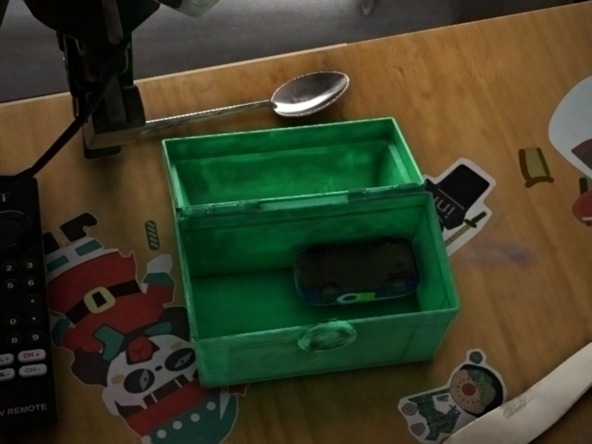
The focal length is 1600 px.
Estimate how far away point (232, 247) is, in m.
0.867
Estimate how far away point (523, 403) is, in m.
0.855
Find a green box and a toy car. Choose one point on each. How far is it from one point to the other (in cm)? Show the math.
Green box: pixel (270, 331), depth ≈ 80.8 cm
Toy car: pixel (330, 275), depth ≈ 86.8 cm
Difference in the image plane ≈ 4.1 cm
Depth difference = 86.8 - 80.8 = 6.0 cm
Straight-line distance = √(difference in the image plane² + depth difference²) = √(4.1² + 6.0²) = 7.3 cm
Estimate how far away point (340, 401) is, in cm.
85.5
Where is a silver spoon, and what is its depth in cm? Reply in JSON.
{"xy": [296, 91], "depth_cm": 96.4}
